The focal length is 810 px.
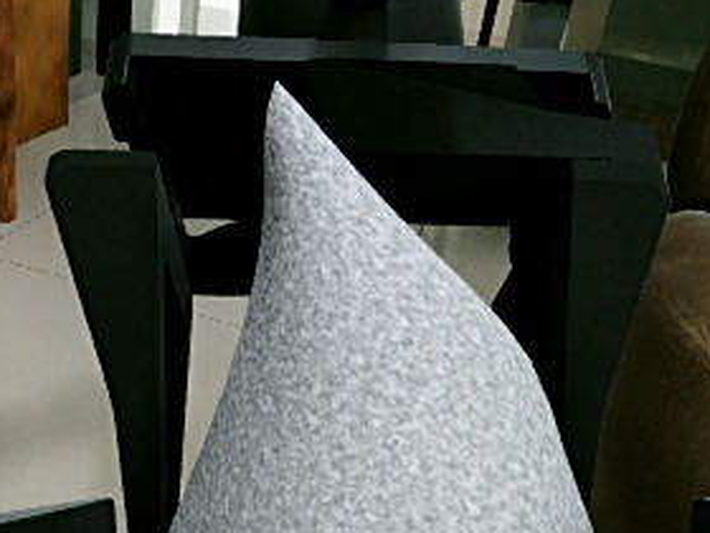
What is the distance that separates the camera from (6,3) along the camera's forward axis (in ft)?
3.848

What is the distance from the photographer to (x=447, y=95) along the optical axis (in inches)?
6.27

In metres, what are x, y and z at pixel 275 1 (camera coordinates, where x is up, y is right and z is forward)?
(0.059, -0.018, 0.180)

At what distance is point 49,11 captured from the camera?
1610mm

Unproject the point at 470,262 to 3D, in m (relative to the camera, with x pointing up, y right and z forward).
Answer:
(0.008, 0.208, 1.473)

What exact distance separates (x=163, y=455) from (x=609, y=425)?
1.928 ft

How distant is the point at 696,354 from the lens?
1.777 feet

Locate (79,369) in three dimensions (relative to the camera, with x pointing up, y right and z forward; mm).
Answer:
(-126, -339, 1009)

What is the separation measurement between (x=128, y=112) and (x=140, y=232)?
0.102ft

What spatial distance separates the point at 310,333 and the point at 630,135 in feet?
0.277

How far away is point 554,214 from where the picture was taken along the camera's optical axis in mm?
159

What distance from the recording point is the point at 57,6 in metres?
1.630

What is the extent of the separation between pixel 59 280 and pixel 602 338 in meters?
1.146

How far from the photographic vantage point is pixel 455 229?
5.250 ft

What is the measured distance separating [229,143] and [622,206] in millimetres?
86

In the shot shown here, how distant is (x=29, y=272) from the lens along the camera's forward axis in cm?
119.6

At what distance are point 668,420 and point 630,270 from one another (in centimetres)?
45.9

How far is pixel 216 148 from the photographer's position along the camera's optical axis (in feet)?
0.609
